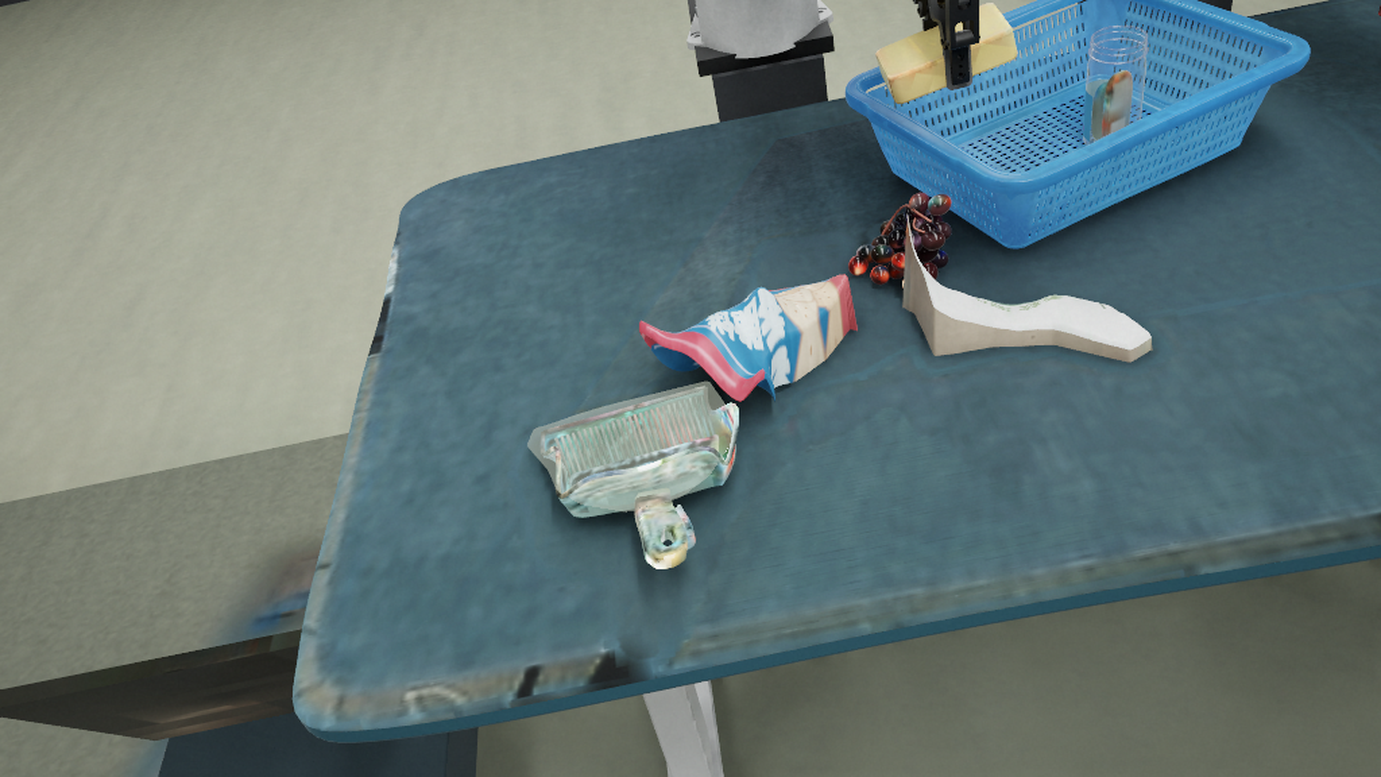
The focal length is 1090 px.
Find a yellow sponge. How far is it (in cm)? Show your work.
Pixel: (906, 77)
Edges: (883, 78), (942, 55)
Size in the image = sqrt((942 - 883)**2 + (78 - 55)**2) = 63 px
Actual size ~ 5.2 cm
Distance from the camera = focal length * actual size / size in the image = 1090 * 5.2 / 63 = 90.0 cm
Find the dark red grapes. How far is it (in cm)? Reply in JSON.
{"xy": [923, 234], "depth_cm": 93.9}
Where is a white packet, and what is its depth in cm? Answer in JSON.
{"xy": [981, 324], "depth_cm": 88.6}
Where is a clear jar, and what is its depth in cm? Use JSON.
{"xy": [1121, 104], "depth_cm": 103.2}
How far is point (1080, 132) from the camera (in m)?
1.108
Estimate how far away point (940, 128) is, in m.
1.125
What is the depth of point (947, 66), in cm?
92.1
